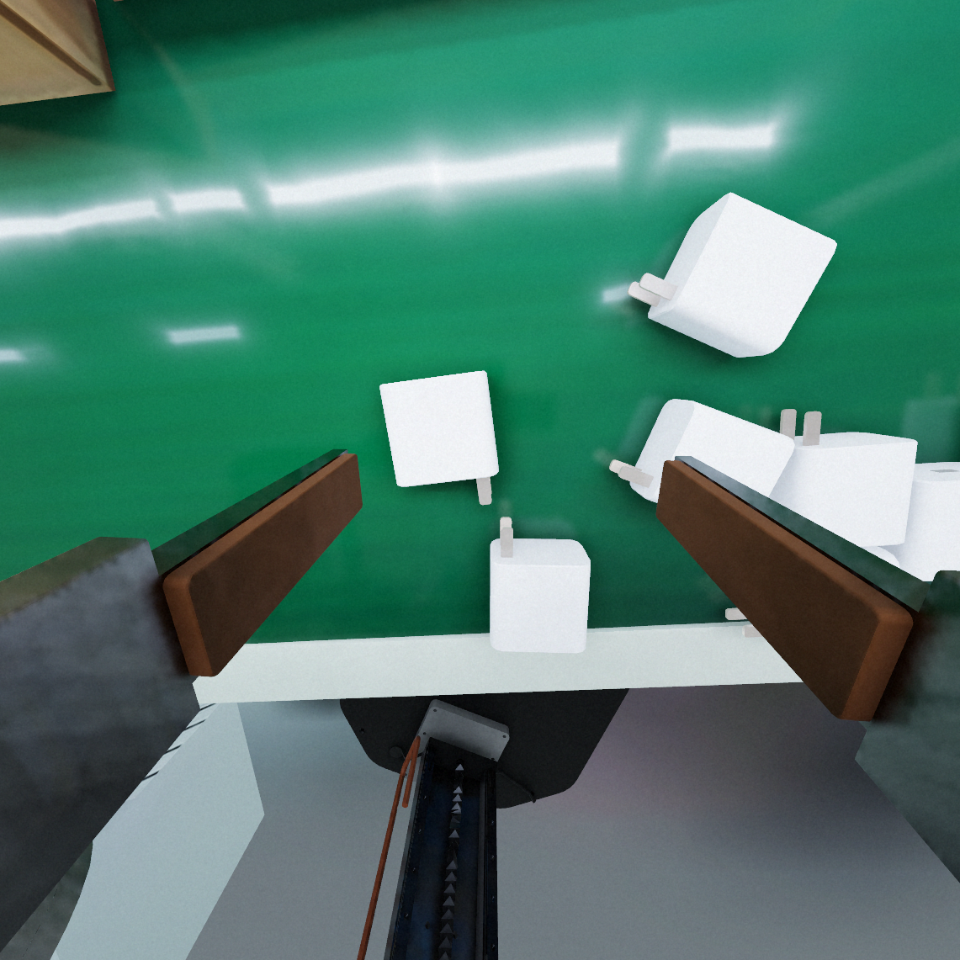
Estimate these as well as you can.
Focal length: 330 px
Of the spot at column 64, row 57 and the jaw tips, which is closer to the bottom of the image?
the jaw tips
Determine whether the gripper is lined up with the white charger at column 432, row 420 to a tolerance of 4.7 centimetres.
yes
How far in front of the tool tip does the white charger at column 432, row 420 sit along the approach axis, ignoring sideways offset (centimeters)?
~6.9 centimetres
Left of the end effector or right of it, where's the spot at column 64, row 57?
left
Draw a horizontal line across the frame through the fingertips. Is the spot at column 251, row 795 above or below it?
below
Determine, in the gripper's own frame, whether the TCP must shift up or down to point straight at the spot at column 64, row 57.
up
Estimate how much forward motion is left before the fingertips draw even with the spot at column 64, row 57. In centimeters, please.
~9.1 centimetres
